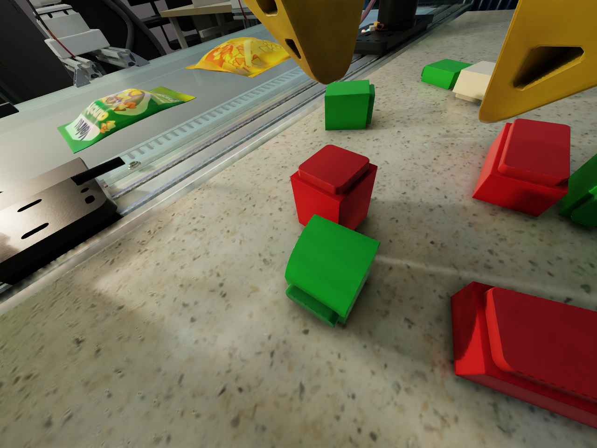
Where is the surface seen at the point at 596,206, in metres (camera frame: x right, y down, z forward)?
(0.146, -0.008, 0.098)

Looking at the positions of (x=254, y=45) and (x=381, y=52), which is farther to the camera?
(x=254, y=45)

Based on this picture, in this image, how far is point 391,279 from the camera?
0.339 feet

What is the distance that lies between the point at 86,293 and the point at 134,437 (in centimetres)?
8.7

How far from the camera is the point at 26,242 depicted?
0.131m

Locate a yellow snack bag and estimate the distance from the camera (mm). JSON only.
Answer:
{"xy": [264, 52], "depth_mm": 353}

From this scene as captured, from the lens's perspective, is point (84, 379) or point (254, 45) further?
point (254, 45)

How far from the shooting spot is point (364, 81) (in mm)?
186

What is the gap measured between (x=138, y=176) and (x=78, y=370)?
0.537ft

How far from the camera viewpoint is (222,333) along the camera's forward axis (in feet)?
0.320

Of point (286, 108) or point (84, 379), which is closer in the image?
point (84, 379)

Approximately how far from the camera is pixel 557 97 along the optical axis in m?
0.028

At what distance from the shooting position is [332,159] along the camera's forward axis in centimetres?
10.0

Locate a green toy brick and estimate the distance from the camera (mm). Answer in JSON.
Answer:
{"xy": [354, 107], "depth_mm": 180}

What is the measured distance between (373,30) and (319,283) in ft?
1.544

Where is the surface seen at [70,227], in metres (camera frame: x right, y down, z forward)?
(-0.158, 0.002, 0.139)

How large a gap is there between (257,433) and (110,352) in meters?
0.082

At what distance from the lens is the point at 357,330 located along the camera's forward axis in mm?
91

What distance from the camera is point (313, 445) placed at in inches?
2.80

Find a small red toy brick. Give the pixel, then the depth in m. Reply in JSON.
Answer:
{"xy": [332, 173], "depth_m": 0.093}
